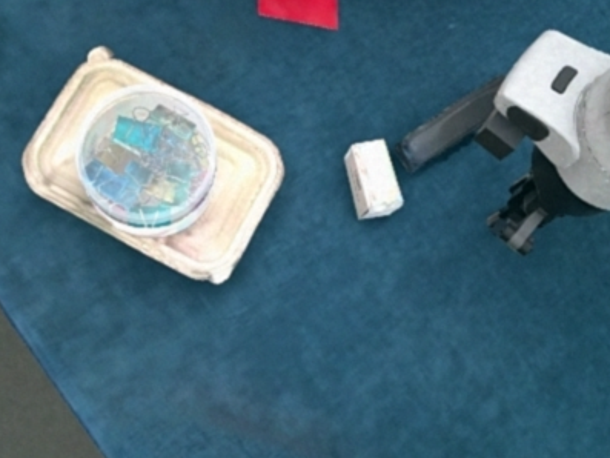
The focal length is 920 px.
Estimate the distance from the camera to the dark grey stapler near (430, 132). -> 79.8 cm
Give an estimate of the distance between the small white box near (380, 194) and the dark grey stapler near (430, 132). -> 7.3 cm
The surface at (384, 179) and the surface at (587, 145): which one is nearer to the camera? -> the surface at (587, 145)
Is the small white box near (380, 194) less than 40 cm away from where the picture was taken? (yes/no) -> no
Looking at this photo, what's the depth of the surface at (556, 177)? -> 64.2 cm
